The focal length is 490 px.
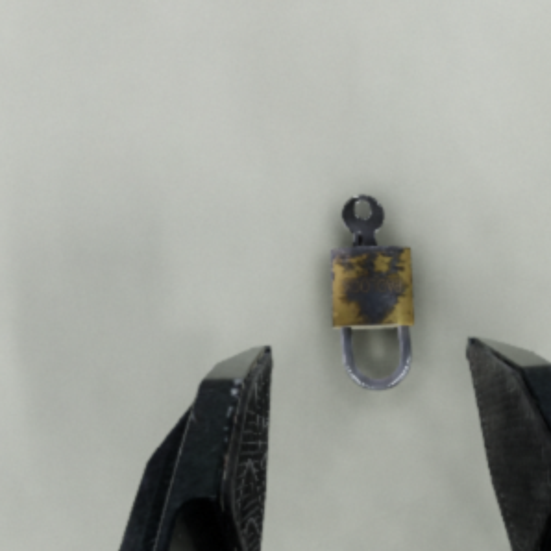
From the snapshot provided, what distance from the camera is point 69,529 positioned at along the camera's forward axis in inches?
5.86

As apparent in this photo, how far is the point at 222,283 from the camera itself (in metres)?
0.158

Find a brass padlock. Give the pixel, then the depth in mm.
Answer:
(379,283), 140 mm

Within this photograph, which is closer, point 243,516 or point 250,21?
point 243,516

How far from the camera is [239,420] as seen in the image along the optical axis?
2.76 inches

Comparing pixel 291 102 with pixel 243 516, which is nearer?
pixel 243 516

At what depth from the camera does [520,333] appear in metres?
0.143

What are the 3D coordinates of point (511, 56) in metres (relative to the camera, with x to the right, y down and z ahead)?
(0.089, -0.089, 0.162)

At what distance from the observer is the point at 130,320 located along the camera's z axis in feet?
0.523

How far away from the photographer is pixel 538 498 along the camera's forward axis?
0.060 meters

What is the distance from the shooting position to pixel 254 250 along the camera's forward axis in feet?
0.520

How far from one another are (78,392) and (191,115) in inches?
4.17

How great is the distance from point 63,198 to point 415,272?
0.130m

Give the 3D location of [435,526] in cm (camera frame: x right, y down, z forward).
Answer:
(5.0, 8.0, 13.5)

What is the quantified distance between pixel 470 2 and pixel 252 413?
7.20 inches

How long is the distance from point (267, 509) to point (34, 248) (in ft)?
0.413

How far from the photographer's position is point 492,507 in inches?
5.25
